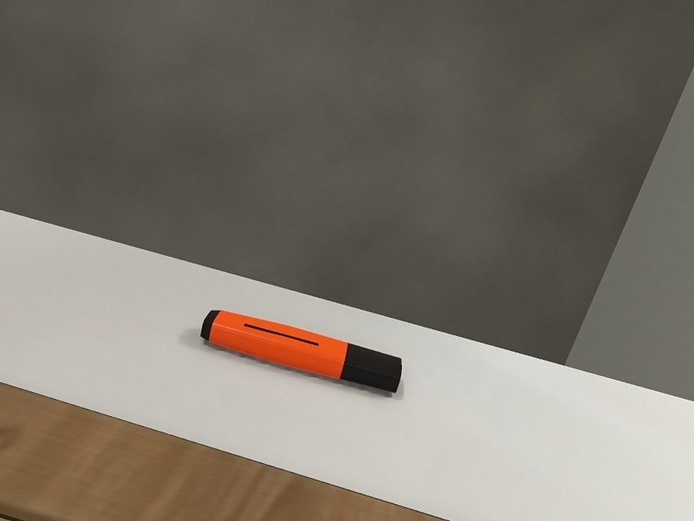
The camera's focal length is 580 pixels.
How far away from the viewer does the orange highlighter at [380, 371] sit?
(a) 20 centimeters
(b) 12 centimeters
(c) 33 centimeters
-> c
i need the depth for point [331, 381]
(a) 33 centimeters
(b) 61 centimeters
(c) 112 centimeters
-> a
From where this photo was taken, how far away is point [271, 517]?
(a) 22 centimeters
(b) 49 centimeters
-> a
